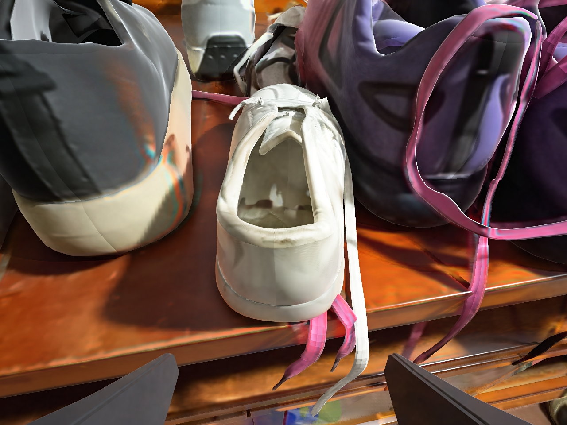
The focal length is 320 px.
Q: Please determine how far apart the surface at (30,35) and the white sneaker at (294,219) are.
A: ~19.3 centimeters
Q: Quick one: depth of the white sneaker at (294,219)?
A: ~17.8 centimeters
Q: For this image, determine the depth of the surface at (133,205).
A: ~16.7 centimeters
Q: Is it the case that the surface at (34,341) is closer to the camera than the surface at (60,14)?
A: yes
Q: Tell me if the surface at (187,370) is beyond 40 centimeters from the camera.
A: no
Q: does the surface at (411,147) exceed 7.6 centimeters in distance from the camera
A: yes
